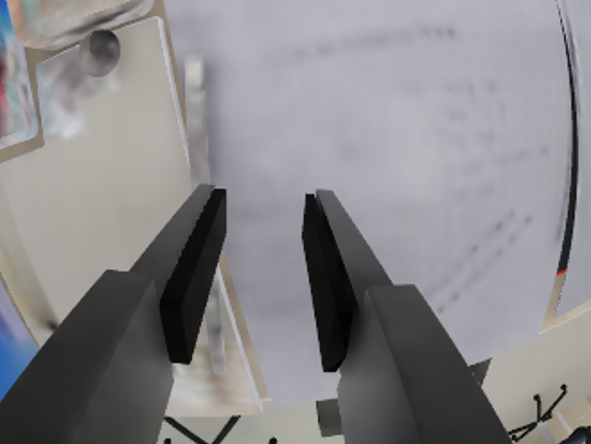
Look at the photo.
(1) Depth of the grey rod @ column 200, row 135 from the viewer?
Solution: approximately 11.3 cm
(2) Is the distance from the camera to the small grey knob @ column 97, row 44 greater than the distance to pixel column 105, row 196?
Solution: nope
(3) Give me the depth of pixel column 421, row 90.
Solution: approximately 12.2 cm
(4) Taking pixel column 36, row 126 as the reference, how far behind it is pixel column 469, row 324 in depth?
Solution: approximately 6.1 cm
(5) which is nearer, pixel column 584, row 220 or pixel column 157, row 24
Solution: pixel column 157, row 24
(6) If you measured straight from the grey rod @ column 200, row 135 to pixel column 105, row 196 with a ruler, what would you get?
Solution: approximately 5.5 cm
(7) Roughly how far is the small grey knob @ column 97, row 44 from pixel column 421, row 90 in the actual scene?
Solution: approximately 13.2 cm
